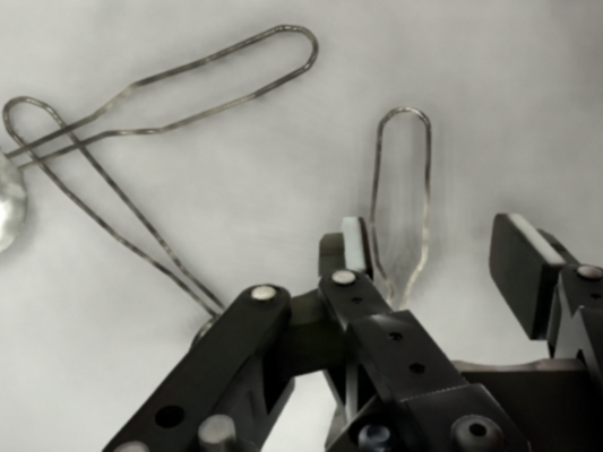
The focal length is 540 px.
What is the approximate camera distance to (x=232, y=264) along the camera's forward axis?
202mm

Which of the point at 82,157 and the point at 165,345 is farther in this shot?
the point at 165,345

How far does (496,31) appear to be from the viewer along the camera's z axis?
0.156 meters

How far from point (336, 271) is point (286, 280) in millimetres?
81

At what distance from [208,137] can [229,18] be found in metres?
0.038

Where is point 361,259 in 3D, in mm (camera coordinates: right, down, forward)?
(15, 8, 137)

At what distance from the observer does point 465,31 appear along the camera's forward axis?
0.512 ft

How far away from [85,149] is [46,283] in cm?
6.3

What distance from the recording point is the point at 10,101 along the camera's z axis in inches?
6.56

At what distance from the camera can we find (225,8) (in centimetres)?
15.4

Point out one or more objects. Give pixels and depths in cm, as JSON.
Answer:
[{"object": "small steel ladle", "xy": [191, 293], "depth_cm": 20.7}, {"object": "small metal utensil", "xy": [428, 183], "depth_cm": 17.8}]

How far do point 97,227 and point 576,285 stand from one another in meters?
0.154

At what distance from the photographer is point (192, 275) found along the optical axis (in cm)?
20.5

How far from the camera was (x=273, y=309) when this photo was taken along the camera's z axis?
11.4 cm

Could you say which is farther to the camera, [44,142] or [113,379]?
[113,379]

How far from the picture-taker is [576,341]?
10.2cm

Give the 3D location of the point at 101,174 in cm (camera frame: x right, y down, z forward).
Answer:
(-6.7, -1.7, 18.0)

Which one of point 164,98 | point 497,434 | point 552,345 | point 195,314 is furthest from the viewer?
point 195,314
